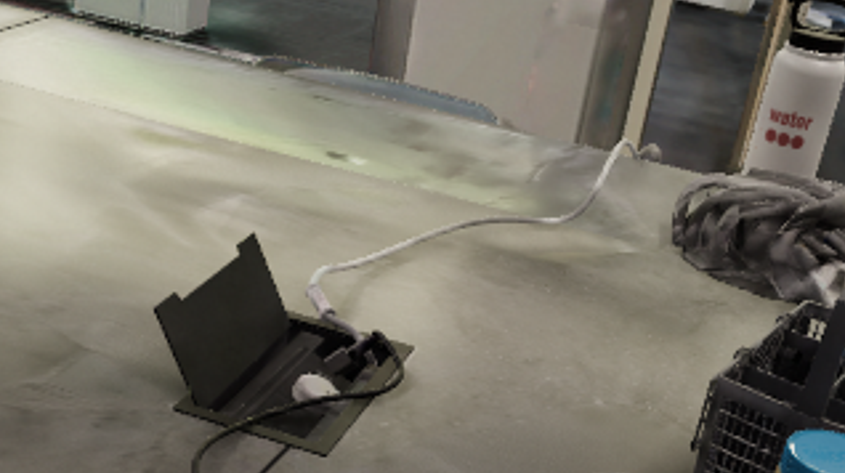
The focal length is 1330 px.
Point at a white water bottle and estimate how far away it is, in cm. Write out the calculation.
Position in the image: (795, 83)
Endpoints: (760, 104), (829, 124)
Span in pixels = sqrt((829 - 760)**2 + (124 - 104)**2) = 72 px
Physical span ~ 9.0 cm
Depth = focal length * physical span / span in pixels = 1330 * 9.0 / 72 = 166.2 cm
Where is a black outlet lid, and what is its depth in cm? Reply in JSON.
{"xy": [224, 320], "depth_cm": 115.8}
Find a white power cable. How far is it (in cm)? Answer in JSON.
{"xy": [322, 314], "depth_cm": 124.4}
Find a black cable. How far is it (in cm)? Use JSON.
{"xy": [346, 360], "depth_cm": 121.6}
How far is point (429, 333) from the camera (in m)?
1.285
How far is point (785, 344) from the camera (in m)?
1.134
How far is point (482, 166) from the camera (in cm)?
177.4
